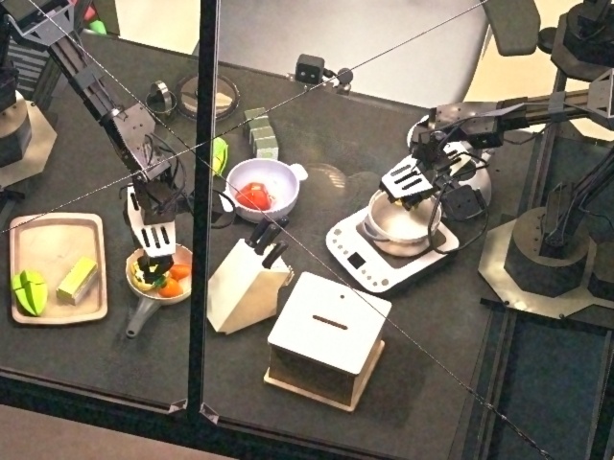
From where the picture was taken, the knife block at (232, 294) is about 3.17 m away.
From where the picture was taken, the surface at (335, 328) is about 3.10 m away.
A string stretched from the white-topped box at (338, 334) to the surface at (570, 12) would measure 0.85 m.
The z-distance from the camera to the white-topped box at (338, 334) is 3.10 m.
In camera coordinates, the surface at (608, 2) has a depth of 3.55 m.
